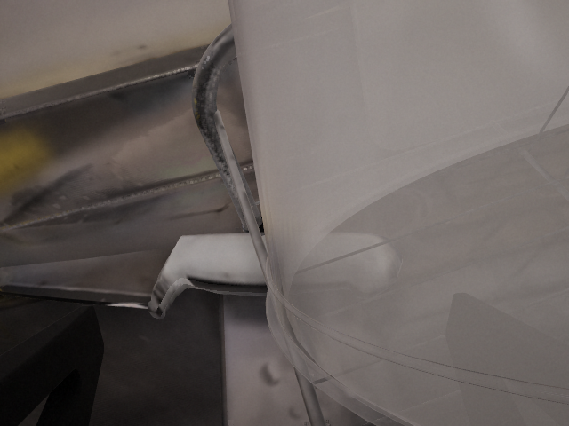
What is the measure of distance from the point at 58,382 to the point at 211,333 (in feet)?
0.959

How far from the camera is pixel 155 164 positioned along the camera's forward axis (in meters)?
0.369

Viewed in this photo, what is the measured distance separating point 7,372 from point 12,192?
0.339 metres

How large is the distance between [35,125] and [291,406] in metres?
0.259

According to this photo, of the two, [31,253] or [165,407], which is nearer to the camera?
[31,253]

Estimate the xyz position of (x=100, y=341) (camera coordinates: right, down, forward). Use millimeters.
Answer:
(-44, 31, 115)

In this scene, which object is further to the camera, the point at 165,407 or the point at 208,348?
the point at 165,407

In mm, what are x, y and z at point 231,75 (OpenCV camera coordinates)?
(-37, -95, 329)

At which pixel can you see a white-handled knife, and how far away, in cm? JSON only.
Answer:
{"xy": [226, 273], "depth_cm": 27.1}

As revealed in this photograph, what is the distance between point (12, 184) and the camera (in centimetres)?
36.6

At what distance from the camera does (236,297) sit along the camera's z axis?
0.954 feet

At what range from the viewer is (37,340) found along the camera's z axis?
0.297 feet

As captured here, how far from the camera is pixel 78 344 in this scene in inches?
4.02

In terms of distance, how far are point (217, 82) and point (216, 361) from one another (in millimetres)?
253

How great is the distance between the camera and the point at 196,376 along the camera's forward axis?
41.8 cm

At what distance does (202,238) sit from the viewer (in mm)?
292

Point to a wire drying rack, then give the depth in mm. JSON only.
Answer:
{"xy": [216, 59], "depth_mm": 236}

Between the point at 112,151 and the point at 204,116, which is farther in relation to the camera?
the point at 112,151

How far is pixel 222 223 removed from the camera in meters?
0.342
